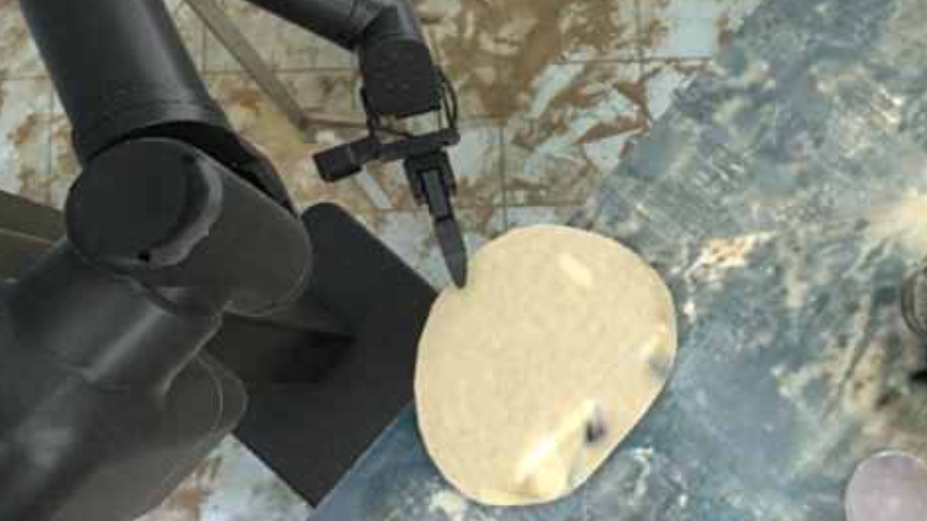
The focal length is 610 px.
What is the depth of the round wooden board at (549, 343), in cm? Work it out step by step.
Physical size ≈ 35.2 cm
Opposite edges: (438, 469), (631, 252)
Size in the image = √((631 − 438)² + (469 − 252)²) = 290 px
Distance = focal length × physical size / size in the image = 610 × 35.2 / 290 = 74.0 cm
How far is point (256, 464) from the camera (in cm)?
174.1
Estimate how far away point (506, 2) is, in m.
1.93
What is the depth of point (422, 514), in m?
0.74
